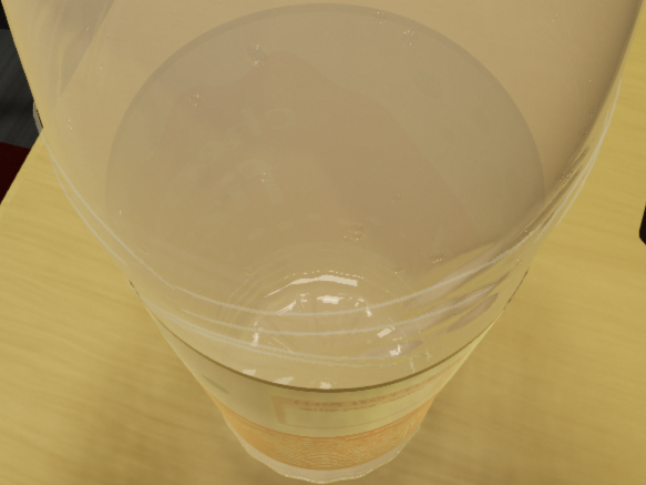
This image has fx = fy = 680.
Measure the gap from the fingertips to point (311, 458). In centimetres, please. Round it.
8 centimetres.
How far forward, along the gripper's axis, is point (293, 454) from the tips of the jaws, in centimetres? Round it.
2 centimetres.
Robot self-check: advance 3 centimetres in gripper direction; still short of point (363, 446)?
No.
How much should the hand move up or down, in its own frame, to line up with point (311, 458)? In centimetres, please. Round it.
Move the gripper 8 centimetres down.
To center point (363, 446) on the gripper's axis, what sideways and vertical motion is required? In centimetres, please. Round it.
Right by 1 centimetre / down by 7 centimetres.
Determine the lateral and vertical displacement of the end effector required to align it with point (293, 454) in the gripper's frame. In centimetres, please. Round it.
It's 1 centimetre left and 7 centimetres down.
